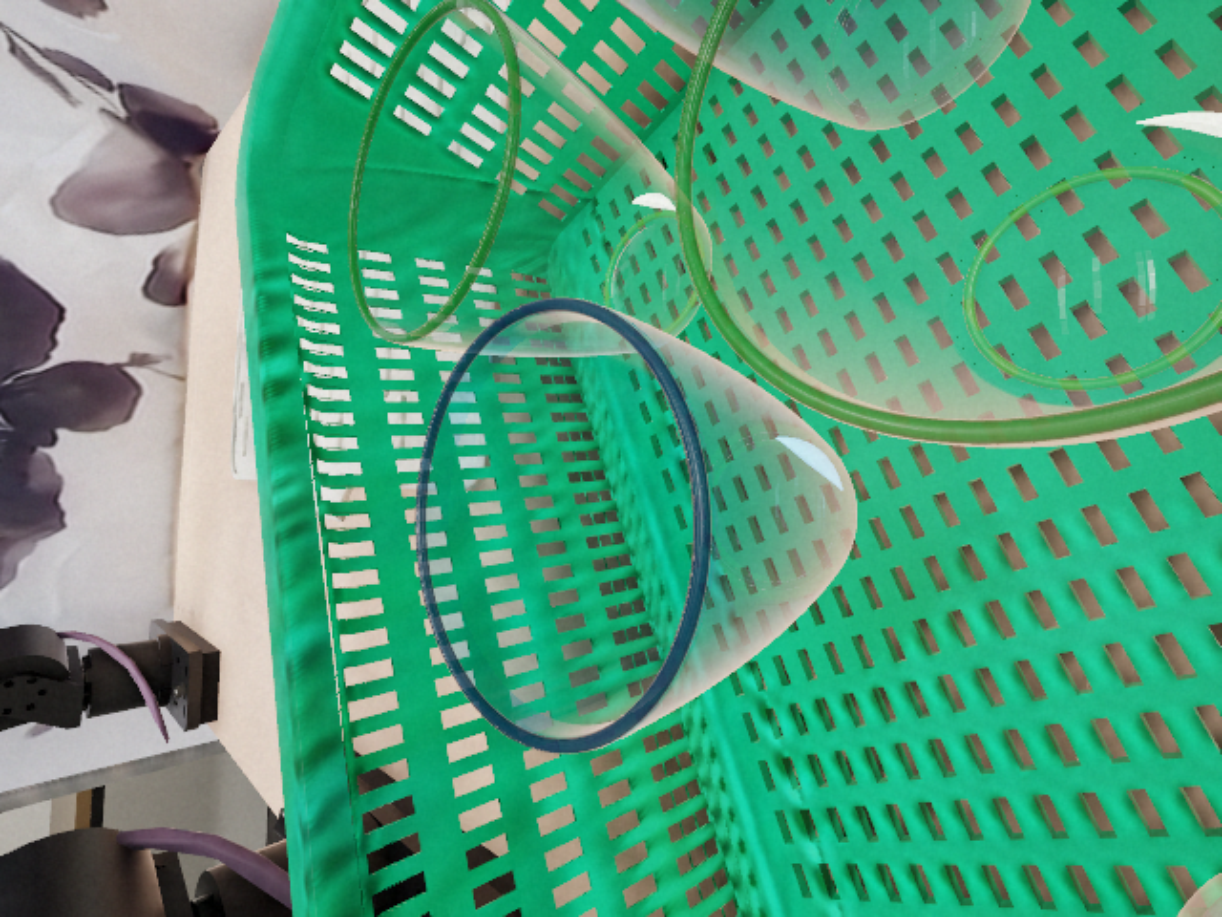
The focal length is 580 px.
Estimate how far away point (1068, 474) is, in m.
0.12
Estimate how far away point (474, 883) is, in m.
0.13
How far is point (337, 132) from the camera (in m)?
0.18
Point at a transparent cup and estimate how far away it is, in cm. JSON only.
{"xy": [631, 560], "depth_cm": 15.1}
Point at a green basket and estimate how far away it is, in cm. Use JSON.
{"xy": [287, 178], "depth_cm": 18.0}
